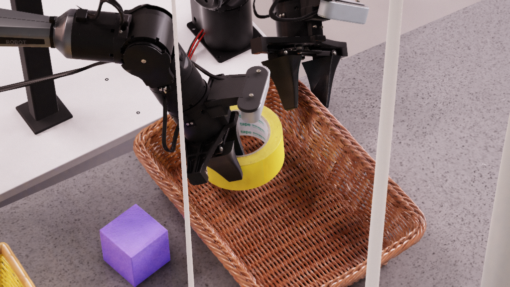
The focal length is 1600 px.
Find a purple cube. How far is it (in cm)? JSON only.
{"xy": [121, 244], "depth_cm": 191.1}
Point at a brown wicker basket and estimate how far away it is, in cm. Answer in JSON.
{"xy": [213, 239], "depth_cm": 190.8}
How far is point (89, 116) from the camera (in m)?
2.232
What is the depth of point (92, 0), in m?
2.385
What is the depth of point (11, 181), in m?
2.157
